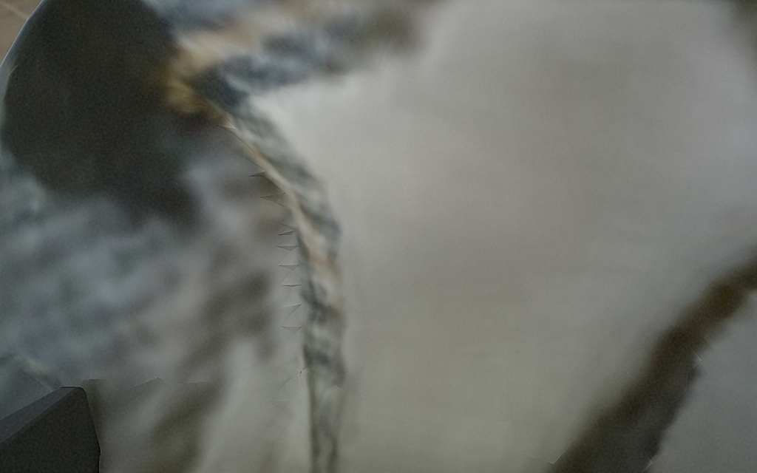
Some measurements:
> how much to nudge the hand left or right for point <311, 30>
About 1.4 cm left, I think.
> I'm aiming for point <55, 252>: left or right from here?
Left for point <55, 252>.
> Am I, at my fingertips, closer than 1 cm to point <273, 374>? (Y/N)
N
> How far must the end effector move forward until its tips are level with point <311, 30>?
0.6 cm along the approach axis.
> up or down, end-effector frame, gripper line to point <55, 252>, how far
2.0 cm up in the wrist view.
